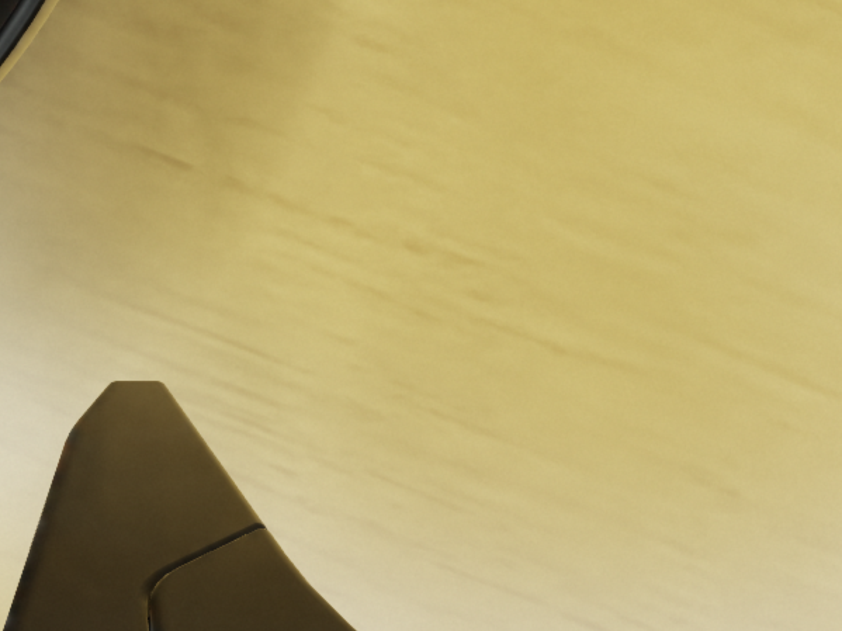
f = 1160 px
How much up-down offset separates the surface at x=422, y=470 from the TCP's approach line in the tool frame? Answer in a sentence.
Answer: The TCP, moving up or down in the tool frame to center on the surface at x=422, y=470, needs to go 0.060 meters down.
Could you work out how far sideways the hand has to go to line up with the surface at x=787, y=326? Answer in a sentence.
Answer: The arm's lateral step to align the jaws with the surface at x=787, y=326 is 0.107 meters to the right.
Say whether the surface at x=627, y=443 is left of the gripper. Answer yes or no.
Answer: no
Should the jaws be shifted right to match up with the surface at x=422, y=470? Answer yes or no.
Answer: yes
What's the z-distance of the surface at x=627, y=443 from the camera? Tell me briefly.
Answer: The depth of the surface at x=627, y=443 is 0.216 meters.
